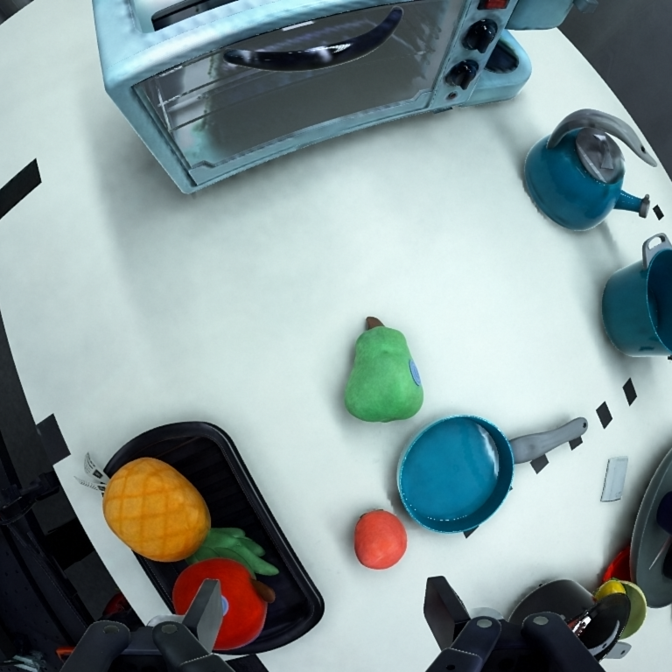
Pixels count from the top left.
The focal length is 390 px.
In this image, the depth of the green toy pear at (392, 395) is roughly 29.8 cm.
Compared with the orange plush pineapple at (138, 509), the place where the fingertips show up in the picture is lower.
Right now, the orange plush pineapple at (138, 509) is 19.3 cm from the gripper tips.
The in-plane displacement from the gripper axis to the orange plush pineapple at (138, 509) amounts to 14.4 cm left and 1.6 cm down.
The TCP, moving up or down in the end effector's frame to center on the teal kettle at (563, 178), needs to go 28.9 cm up.
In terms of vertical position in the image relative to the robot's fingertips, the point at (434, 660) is further down.
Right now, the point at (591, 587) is 43.7 cm from the gripper tips.
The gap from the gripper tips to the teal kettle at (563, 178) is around 41.2 cm.
